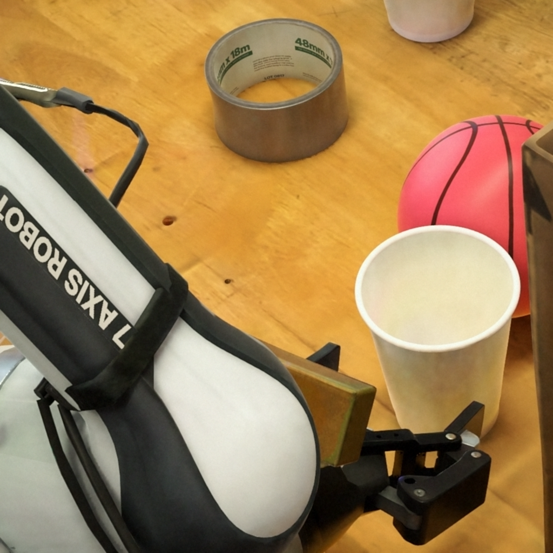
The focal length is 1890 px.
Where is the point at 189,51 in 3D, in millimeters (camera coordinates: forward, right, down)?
(1326, -61, -158)

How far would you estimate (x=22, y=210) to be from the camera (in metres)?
0.653

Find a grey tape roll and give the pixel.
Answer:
(323,110)

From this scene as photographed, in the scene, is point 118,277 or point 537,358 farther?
point 537,358

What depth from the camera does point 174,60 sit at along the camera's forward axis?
1.322 m

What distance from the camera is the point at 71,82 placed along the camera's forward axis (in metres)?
1.319

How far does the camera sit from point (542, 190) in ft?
2.599

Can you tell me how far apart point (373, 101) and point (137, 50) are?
181 mm

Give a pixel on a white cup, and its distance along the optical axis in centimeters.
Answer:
(465, 307), 106.8 centimeters

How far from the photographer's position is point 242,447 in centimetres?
70.4

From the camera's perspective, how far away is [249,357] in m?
0.721

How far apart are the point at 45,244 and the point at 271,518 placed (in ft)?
0.463

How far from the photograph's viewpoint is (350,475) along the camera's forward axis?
3.031 feet

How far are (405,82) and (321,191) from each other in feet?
0.370

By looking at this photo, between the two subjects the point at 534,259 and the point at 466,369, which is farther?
the point at 466,369

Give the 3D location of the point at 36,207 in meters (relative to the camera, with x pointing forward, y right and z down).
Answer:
(0.660, -0.084, -0.024)

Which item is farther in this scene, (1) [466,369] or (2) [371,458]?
(1) [466,369]

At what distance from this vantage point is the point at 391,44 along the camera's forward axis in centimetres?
130.5

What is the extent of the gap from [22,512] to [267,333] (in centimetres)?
41.7
